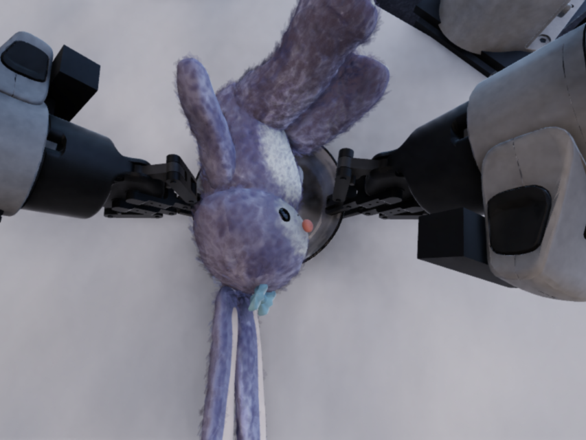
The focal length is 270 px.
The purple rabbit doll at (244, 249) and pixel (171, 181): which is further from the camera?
In this photo, of the purple rabbit doll at (244, 249) and pixel (171, 181), the more distant one is pixel (171, 181).

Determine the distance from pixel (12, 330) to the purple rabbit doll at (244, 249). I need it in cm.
Measured in 3D, the distance from pixel (12, 330) to the purple rabbit doll at (244, 249) is 36.0 cm.

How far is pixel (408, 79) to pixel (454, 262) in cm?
As the crow flies, pixel (408, 79) to pixel (454, 262) is 35.8 cm.

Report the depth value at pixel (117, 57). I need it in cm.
Looking through the camera, pixel (117, 57) is about 43.7 cm away.

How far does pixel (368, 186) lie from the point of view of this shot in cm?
In camera coordinates, pixel (368, 186) has a depth of 23.6 cm.

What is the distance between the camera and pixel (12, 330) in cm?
Pixel (12, 330) appears at a camera distance of 31.6 cm.

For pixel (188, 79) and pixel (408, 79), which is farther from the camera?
Of pixel (188, 79) and pixel (408, 79), the one sitting further away is pixel (408, 79).

